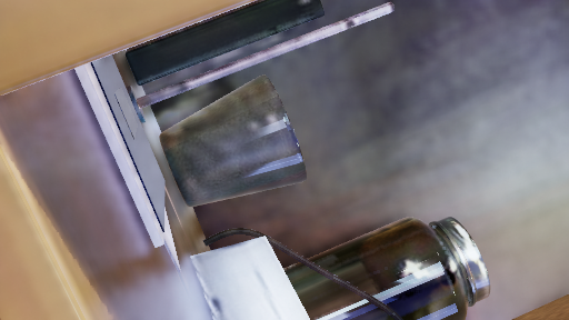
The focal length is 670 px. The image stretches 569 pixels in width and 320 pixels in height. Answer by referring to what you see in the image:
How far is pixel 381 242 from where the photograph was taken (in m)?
0.45

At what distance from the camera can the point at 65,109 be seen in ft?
0.43

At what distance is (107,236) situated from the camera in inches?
4.82

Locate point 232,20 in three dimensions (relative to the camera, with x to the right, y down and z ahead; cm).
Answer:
(-3.2, -8.6, 41.0)

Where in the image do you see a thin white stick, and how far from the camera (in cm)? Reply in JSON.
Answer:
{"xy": [281, 49], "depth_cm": 32.3}

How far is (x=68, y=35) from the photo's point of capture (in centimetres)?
7.6

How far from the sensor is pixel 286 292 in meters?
0.28

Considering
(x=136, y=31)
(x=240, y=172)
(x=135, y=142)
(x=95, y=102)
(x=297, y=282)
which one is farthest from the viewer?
(x=297, y=282)

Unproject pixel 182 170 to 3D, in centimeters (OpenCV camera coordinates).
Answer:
(-6.0, 0.6, 39.3)

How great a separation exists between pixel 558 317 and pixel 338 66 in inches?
10.92

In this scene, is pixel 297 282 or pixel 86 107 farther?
pixel 297 282

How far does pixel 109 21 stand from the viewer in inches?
3.02

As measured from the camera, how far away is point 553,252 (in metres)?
0.56

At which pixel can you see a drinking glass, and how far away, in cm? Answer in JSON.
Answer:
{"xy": [216, 139], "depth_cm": 39.3}

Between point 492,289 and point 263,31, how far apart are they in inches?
11.76

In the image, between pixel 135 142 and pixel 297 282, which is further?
pixel 297 282

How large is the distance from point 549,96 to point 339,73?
0.17 metres

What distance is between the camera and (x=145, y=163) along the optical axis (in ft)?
0.67

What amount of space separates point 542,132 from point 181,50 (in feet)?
0.98
